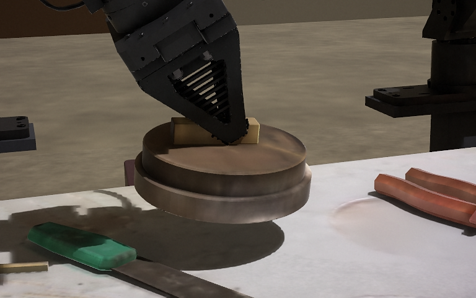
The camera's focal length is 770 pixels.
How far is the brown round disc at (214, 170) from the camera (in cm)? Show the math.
Actual size ≈ 11.7 cm
Endpoints: (134, 170), (310, 170)
Size in pixels = 310 − 134 = 176 px
Depth = focal length × actual size / size in pixels = 770 × 11.7 / 176 = 51.2 cm
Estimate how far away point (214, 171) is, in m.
0.460
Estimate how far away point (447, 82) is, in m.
0.946
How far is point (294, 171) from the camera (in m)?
0.482
